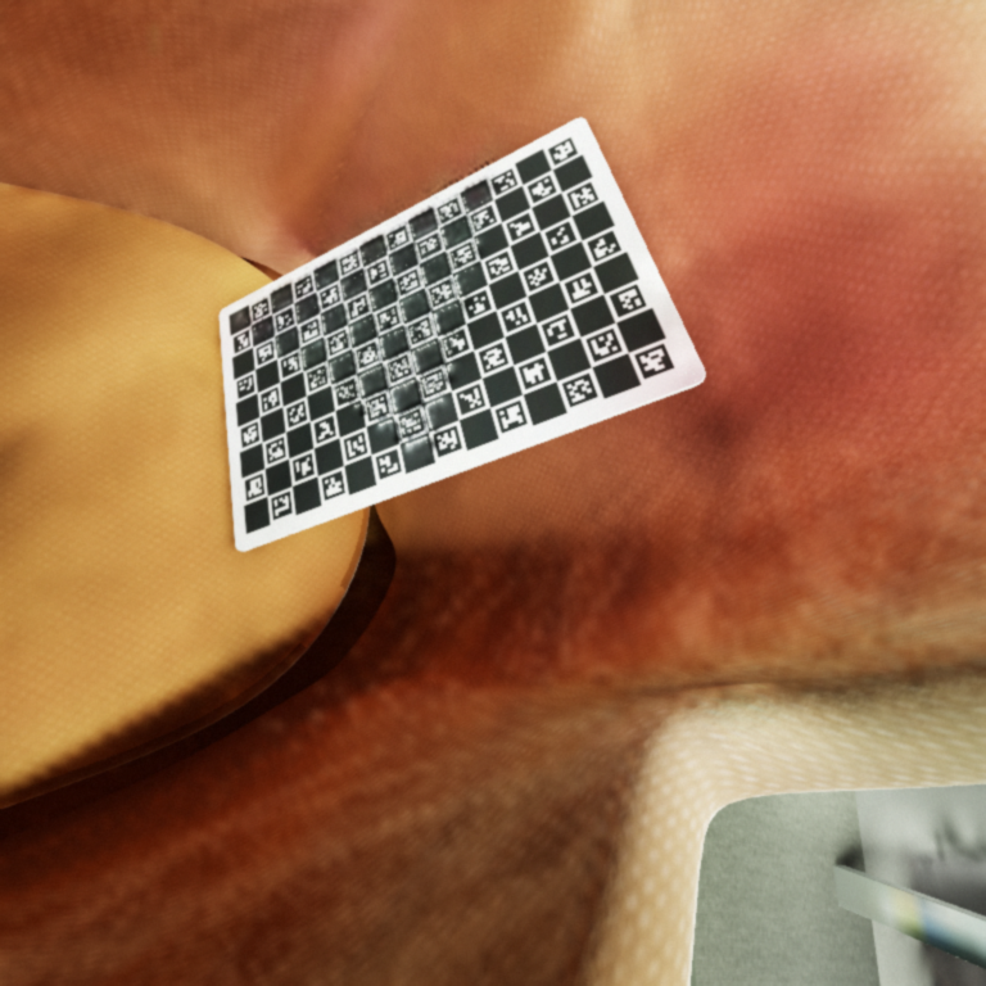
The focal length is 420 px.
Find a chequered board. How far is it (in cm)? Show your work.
Location: (423, 326)
Edge pixels: (228, 445), (647, 247)
Apparent size = √((647 − 228)² + (445 − 247)²) = 463 px
Actual size ≈ 29.8 cm
Distance = focal length × actual size / apparent size = 420 × 29.8 / 463 = 27.0 cm
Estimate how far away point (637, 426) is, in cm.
25.0
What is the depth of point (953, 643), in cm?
12.1
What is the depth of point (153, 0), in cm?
26.8
